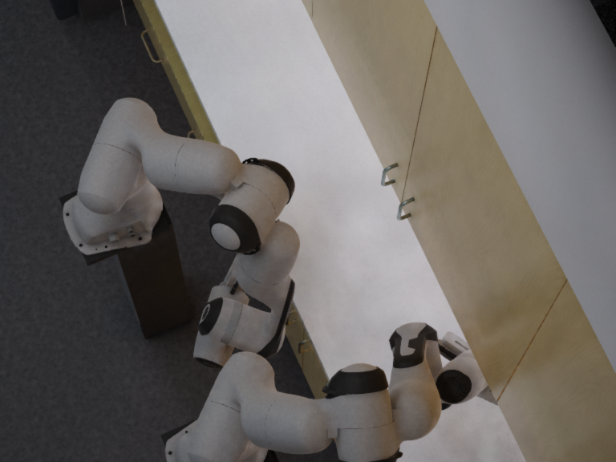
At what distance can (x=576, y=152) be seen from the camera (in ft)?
7.233

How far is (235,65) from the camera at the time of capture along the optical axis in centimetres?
393.6

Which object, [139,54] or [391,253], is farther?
[139,54]

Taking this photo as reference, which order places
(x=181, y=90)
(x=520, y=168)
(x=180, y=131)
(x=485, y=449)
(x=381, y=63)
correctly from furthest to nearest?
(x=180, y=131) > (x=181, y=90) > (x=485, y=449) > (x=381, y=63) > (x=520, y=168)

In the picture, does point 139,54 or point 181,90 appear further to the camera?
point 139,54

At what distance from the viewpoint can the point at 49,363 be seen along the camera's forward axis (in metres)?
4.596

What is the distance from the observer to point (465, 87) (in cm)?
263.8

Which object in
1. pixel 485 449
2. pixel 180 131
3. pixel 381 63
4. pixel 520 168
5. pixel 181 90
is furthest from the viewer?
pixel 180 131

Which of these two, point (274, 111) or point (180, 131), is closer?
point (274, 111)

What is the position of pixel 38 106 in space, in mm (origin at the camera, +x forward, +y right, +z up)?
(4823, -770, 357)

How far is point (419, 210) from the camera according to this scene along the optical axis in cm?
334.1

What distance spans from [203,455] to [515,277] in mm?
788

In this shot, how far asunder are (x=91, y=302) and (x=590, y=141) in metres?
2.712

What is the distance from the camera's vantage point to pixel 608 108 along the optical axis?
2.018 m

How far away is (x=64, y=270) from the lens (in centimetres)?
467.6

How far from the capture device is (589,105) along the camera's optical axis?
207.7 cm

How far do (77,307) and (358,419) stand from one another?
5.681 ft

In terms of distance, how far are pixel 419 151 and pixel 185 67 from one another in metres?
0.982

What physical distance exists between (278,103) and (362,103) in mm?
490

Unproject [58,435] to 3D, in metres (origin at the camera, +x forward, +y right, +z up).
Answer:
(4.537, -0.672, -0.549)

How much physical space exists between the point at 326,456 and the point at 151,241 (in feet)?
3.178

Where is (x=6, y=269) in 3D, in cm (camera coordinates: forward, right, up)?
(467.5, -83.7, -10.6)

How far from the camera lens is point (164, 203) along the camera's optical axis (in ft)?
15.548
